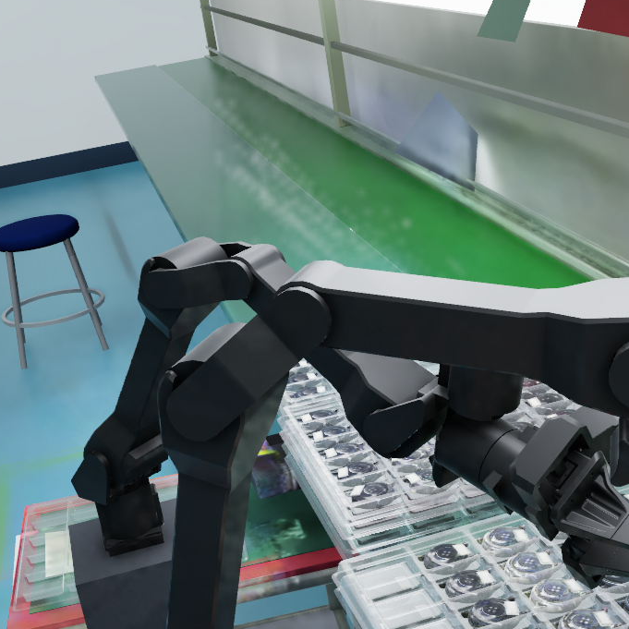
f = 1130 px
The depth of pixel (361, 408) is ninety-three centimetres.
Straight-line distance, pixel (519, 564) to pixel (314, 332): fifty-one centimetres.
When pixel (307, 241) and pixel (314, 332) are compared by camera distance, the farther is pixel (307, 241).
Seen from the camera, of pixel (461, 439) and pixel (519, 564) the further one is pixel (519, 564).
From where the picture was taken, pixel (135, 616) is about one hundred twenty-two centimetres away.
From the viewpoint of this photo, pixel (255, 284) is ninety-seven centimetres away.
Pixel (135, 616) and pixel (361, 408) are forty-five centimetres apart.
